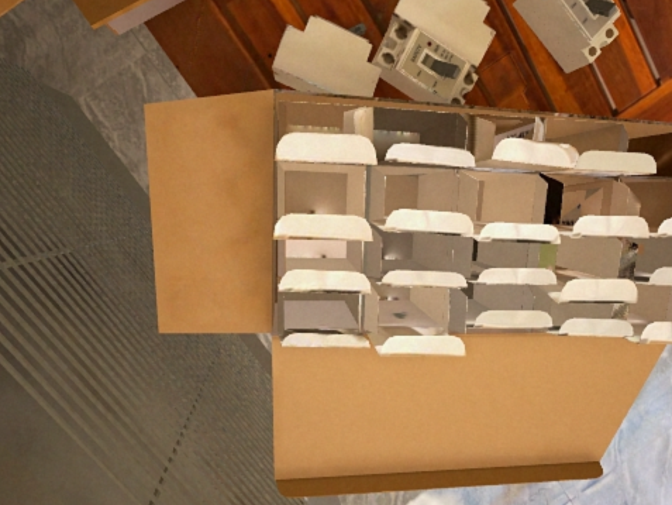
> Now find how far the tipped white breaker @ (303,61) is from the open carton @ (327,127). (in metres)
0.058 metres
> Camera-to-tipped white breaker @ (303,61) range? (in metres)
0.347 metres
> Need to know the nearer one: the spot at (148,127) or the spot at (550,387).
the spot at (148,127)
> I want to know how far the white circuit breaker @ (572,6) is from the camera. (in metres)
0.351 metres
